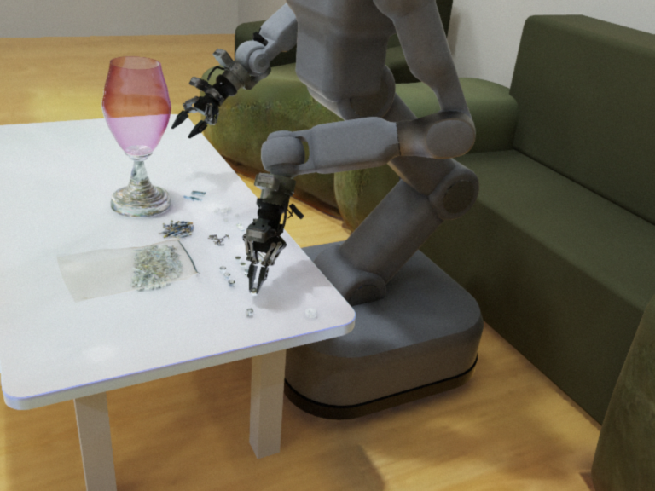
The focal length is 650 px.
Of the two, the pink glass vessel at column 138, row 82 and the surface at column 349, row 216, the farther is the surface at column 349, row 216.
Along the camera's viewing axis, the surface at column 120, row 208 is 171 cm out.
The surface at column 280, row 427 appears at a camera distance of 162 cm.
